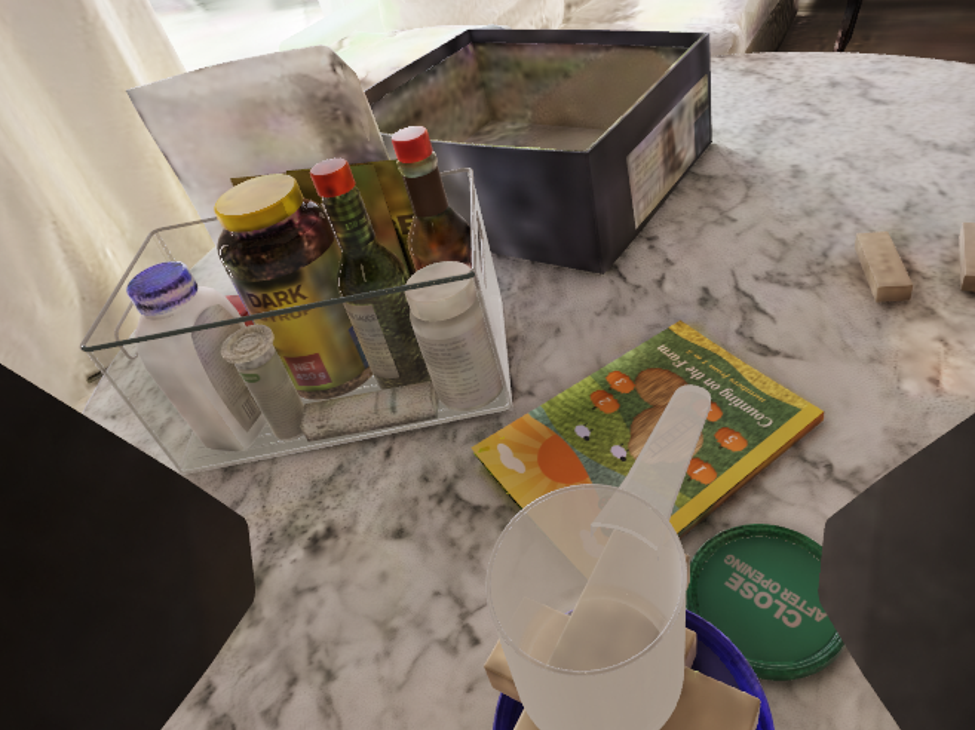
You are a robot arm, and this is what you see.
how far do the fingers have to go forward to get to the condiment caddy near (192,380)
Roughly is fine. 37 cm
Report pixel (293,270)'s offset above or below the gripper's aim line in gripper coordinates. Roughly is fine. 2 cm down
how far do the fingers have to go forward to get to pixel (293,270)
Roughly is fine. 40 cm
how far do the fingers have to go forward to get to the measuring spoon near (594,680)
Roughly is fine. 4 cm
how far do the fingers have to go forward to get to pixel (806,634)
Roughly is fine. 24 cm
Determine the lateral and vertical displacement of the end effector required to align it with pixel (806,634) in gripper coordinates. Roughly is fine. 13 cm to the right / 18 cm down
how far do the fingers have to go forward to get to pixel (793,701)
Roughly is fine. 21 cm
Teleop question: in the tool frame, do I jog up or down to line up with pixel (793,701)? down
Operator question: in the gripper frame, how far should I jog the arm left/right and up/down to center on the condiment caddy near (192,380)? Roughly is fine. 23 cm to the left / 9 cm down
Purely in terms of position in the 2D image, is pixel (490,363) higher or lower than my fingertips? higher
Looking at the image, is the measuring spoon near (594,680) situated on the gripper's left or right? right
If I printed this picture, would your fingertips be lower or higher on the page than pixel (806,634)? higher
